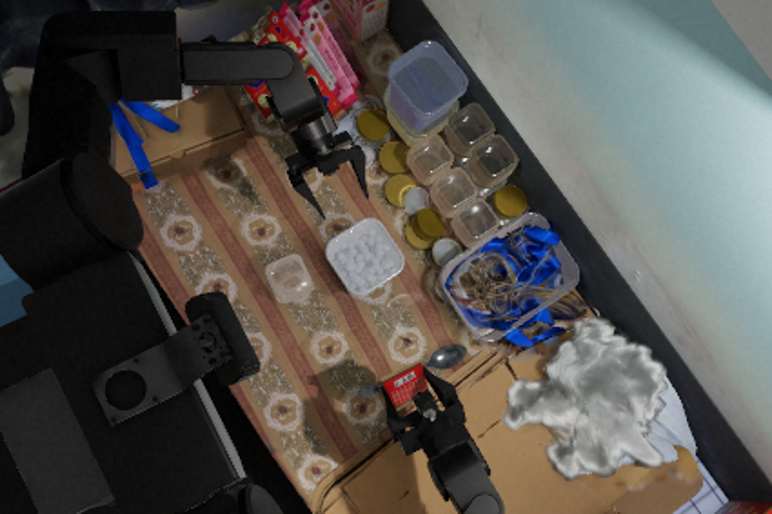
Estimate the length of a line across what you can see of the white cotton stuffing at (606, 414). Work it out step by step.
Physical size ≈ 24.6 cm
Endpoints: (548, 360), (660, 465)
Apparent size = √((660 - 548)² + (465 - 360)²) = 154 px
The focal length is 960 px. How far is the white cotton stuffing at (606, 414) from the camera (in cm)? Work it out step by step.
Depth = focal length · physical size / apparent size = 960 · 24.6 / 154 = 153.4 cm
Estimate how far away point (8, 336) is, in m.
1.64
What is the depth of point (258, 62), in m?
1.33
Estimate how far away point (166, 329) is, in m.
0.98
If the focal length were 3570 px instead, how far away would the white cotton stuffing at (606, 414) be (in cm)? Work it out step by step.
Depth = focal length · physical size / apparent size = 3570 · 24.6 / 154 = 570.3 cm
